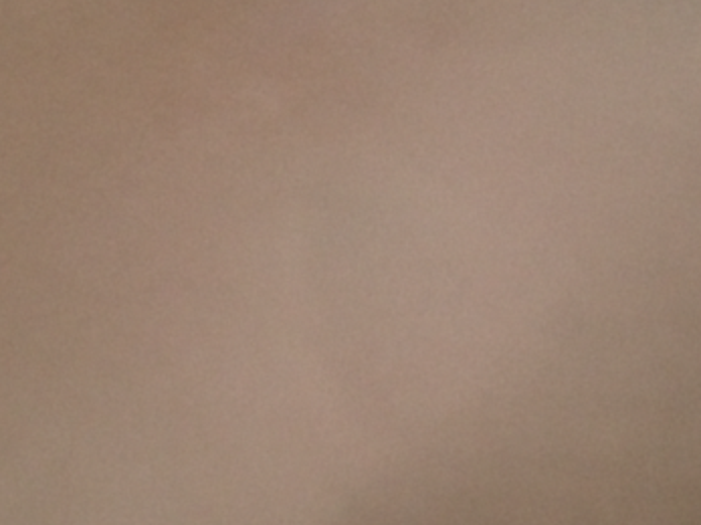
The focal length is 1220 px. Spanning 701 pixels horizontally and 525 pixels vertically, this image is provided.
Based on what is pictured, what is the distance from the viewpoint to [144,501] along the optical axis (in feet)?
1.09

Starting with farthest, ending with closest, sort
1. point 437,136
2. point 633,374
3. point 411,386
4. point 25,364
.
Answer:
point 437,136
point 633,374
point 411,386
point 25,364

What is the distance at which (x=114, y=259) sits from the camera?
1.227 ft

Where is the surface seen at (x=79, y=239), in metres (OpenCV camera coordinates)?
(-0.083, -0.007, 0.375)

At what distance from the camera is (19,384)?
342 millimetres

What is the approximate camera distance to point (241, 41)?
17.40 inches

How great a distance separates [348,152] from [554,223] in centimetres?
7.7

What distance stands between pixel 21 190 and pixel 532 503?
183 mm

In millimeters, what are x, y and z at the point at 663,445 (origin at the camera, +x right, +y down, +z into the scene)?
(98, 57, 387)

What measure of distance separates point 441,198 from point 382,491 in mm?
115

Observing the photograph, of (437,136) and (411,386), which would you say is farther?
(437,136)

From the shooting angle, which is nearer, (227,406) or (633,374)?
(227,406)

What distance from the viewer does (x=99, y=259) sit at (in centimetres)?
37.3

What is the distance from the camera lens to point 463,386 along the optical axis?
0.38 meters

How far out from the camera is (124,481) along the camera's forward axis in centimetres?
33.4

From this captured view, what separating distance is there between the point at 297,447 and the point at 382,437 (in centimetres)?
2.6

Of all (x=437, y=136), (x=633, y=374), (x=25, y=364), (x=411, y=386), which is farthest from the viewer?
(x=437, y=136)

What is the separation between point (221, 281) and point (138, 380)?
0.04 metres

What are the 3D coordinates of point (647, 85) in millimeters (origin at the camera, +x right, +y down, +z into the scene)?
(118, -70, 486)

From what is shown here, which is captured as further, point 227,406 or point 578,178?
point 578,178

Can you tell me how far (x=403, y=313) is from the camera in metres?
0.39

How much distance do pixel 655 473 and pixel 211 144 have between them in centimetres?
17.8

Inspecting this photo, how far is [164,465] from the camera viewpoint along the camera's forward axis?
340 mm
